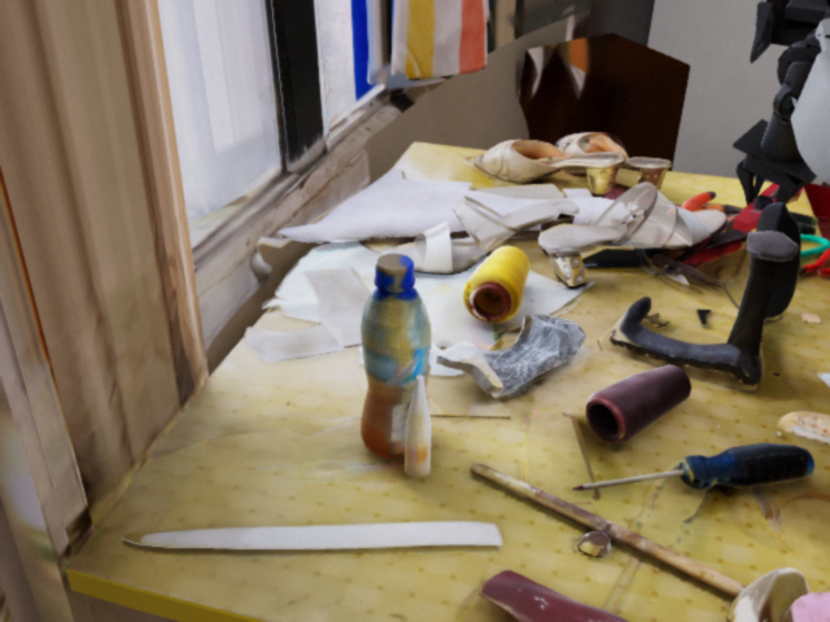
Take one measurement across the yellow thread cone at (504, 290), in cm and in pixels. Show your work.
True size: about 6.9 cm
Endpoints: (479, 265), (519, 305)
Size in the image = sqrt((519 - 479)^2 + (305 - 265)^2) = 57 px
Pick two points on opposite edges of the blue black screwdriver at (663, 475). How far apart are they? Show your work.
True size: about 21.5 cm
Endpoints: (573, 487), (813, 457)
Size in the image = sqrt((813 - 573)^2 + (487 - 457)^2) = 242 px
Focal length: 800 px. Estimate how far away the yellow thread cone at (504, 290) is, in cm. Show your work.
Depth = focal length * true size / size in the image = 800 * 6.9 / 57 = 96.8 cm
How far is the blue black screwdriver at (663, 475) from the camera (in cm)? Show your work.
Depth = focal length * true size / size in the image = 800 * 21.5 / 242 = 71.1 cm
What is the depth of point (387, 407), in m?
0.715
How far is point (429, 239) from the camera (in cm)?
105.8
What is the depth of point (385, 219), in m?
1.127
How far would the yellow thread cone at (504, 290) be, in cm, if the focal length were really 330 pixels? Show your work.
Depth = focal length * true size / size in the image = 330 * 6.9 / 57 = 39.9 cm
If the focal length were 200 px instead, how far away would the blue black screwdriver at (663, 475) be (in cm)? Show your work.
Depth = focal length * true size / size in the image = 200 * 21.5 / 242 = 17.8 cm
